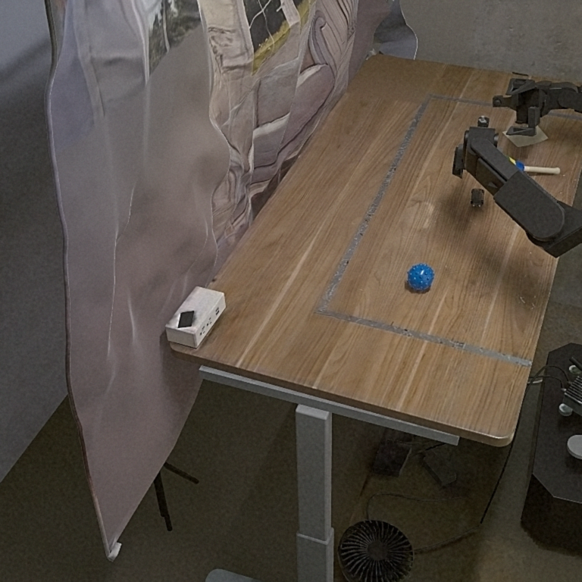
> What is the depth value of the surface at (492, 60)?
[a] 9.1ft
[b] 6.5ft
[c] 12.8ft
a
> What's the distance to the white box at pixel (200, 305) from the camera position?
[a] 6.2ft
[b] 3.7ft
a
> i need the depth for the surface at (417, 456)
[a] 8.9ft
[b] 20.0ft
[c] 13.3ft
a
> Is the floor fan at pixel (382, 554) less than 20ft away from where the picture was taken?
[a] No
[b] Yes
b
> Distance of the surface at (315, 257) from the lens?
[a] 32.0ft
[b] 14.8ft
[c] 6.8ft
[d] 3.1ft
c
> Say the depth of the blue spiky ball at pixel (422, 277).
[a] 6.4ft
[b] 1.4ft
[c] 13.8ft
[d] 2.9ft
a
